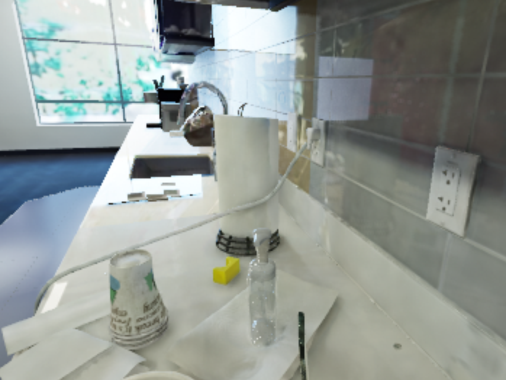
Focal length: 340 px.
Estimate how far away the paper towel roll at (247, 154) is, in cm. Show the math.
Actual size ≈ 19.7 cm
Edge pixels: (245, 116), (250, 202)
Size in pixels = sqrt((250 - 245)^2 + (202 - 116)^2) = 86 px
Depth = focal length * actual size / size in pixels = 340 * 19.7 / 86 = 77.9 cm
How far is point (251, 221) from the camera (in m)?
0.808
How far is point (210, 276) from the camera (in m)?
0.735
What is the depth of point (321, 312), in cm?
61.2
